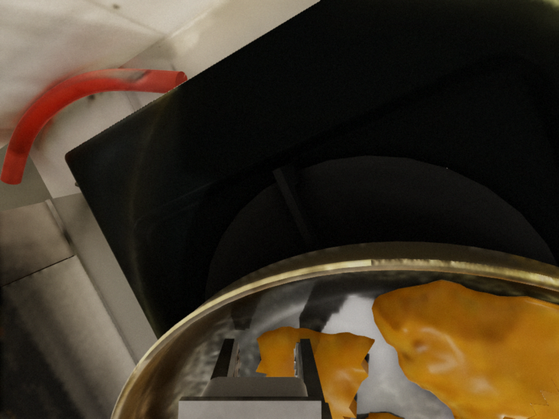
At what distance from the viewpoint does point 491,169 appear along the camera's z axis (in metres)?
0.163

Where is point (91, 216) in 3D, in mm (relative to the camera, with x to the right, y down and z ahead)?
(-184, 7, 329)

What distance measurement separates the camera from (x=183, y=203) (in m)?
0.205

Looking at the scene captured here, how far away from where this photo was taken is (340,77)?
16.3 cm

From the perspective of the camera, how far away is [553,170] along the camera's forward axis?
0.156m

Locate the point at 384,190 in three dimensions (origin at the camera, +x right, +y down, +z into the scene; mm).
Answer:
(53, -10, 170)

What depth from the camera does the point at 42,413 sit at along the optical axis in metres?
0.229

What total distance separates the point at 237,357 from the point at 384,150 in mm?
122

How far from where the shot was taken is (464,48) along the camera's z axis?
0.487 feet

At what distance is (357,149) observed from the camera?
0.176 metres

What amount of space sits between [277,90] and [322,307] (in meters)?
0.110

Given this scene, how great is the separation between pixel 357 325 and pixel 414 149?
0.091 m

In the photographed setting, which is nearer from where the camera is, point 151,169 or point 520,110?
point 520,110

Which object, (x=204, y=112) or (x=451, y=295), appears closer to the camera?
(x=451, y=295)

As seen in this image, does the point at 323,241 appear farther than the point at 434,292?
Yes

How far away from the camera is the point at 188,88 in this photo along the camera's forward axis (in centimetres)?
18.3

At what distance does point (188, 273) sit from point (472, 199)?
0.553 feet

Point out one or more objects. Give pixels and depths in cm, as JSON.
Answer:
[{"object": "red hose", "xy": [94, 82], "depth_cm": 27.1}]
